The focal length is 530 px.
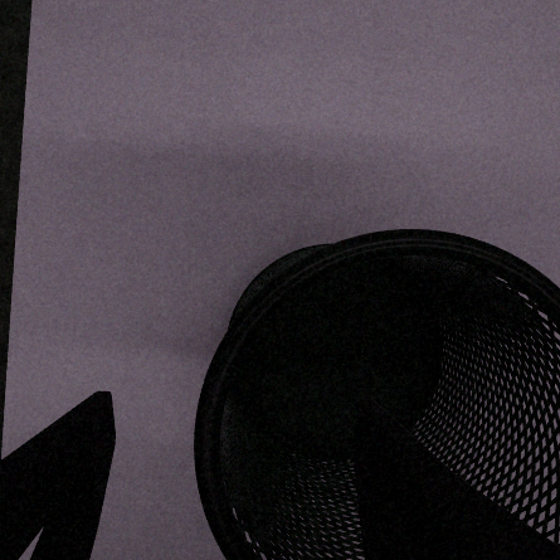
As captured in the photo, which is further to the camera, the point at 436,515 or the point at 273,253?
the point at 273,253

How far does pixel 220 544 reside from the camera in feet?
0.362

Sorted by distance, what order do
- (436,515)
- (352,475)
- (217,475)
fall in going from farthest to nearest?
(352,475)
(217,475)
(436,515)

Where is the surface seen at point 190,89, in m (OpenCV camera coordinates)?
(-0.034, -0.072, 0.195)

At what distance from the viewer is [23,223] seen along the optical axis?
0.638ft

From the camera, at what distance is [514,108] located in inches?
8.08

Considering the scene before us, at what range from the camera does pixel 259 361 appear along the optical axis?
20.6 centimetres

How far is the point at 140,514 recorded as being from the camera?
0.208 metres

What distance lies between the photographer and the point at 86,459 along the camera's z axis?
0.094 metres

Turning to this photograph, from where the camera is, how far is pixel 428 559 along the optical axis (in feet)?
0.240

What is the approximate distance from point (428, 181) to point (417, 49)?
0.051 meters

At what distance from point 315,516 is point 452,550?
0.328ft

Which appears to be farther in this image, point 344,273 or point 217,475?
point 344,273

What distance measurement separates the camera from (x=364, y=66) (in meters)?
0.200

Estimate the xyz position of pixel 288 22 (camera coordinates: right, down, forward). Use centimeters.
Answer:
(0.3, -9.8, 19.6)

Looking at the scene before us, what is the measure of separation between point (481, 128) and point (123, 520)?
20.6cm

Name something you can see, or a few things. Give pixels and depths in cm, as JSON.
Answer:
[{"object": "black mesh cup", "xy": [297, 316], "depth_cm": 20.5}]

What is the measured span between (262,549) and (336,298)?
104mm
